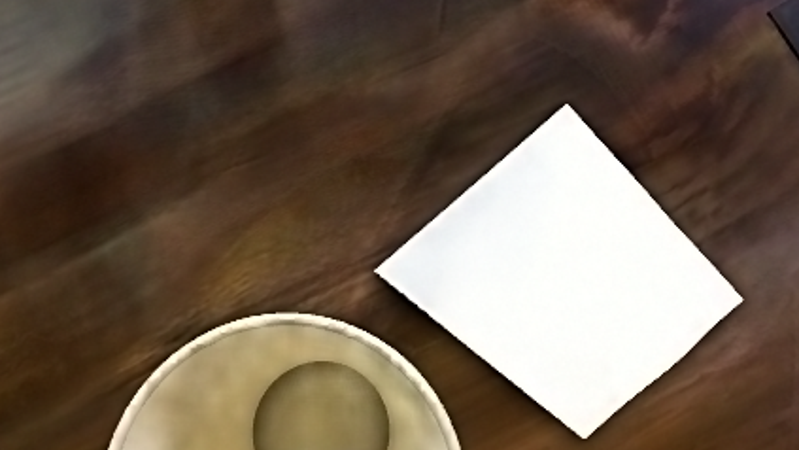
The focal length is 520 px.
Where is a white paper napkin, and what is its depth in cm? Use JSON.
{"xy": [586, 337], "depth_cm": 24.1}
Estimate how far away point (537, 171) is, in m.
0.25
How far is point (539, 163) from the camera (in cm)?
25.2
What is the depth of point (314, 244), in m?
0.25
